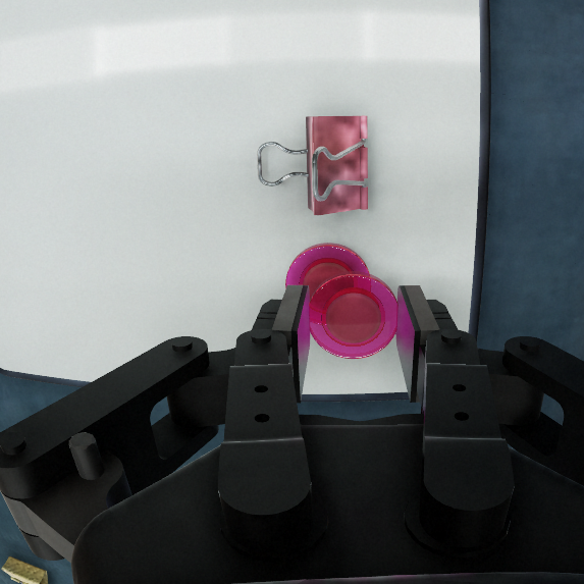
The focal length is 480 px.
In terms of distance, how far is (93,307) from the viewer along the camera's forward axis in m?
0.191

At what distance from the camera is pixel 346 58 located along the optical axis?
0.147 metres

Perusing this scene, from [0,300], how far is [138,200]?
89 mm

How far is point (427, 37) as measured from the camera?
0.465 ft

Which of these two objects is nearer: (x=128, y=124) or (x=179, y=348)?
(x=179, y=348)

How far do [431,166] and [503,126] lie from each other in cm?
3.2

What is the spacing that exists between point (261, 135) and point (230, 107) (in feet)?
0.048

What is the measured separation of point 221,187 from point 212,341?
0.201ft

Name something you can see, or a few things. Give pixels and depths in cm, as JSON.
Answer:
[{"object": "pink binder clip", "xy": [329, 145], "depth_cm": 14.8}, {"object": "yellow binder clip", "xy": [36, 574], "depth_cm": 27.7}]

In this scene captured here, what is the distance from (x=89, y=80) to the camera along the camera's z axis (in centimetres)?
15.8

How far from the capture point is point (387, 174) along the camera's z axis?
0.160m

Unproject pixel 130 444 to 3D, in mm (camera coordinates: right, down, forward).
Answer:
(-33, 32, 93)

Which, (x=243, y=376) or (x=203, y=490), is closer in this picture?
(x=203, y=490)

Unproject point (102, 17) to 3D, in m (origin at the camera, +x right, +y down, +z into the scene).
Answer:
(-0.074, -0.096, 0.149)

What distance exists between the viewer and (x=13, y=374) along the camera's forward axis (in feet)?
0.690

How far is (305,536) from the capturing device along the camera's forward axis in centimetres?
5.9

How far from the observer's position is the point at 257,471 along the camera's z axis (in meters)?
0.062

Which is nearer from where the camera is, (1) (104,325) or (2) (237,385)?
(2) (237,385)
